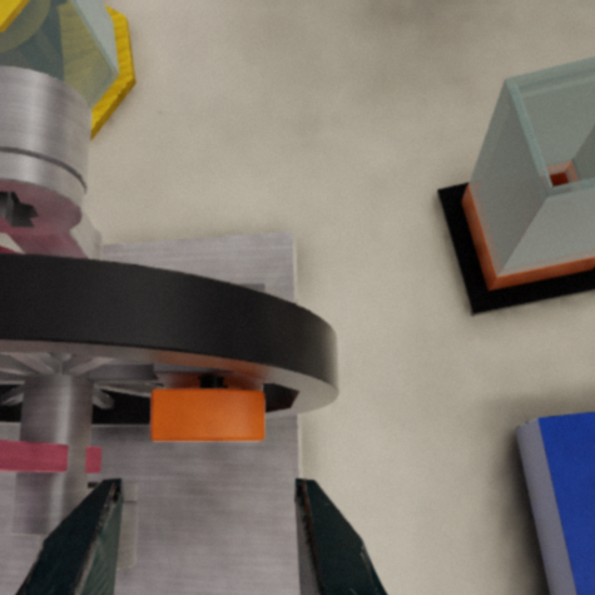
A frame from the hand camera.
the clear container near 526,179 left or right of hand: right
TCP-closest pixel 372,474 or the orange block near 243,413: orange block near 243,413
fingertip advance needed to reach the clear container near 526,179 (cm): 7.1
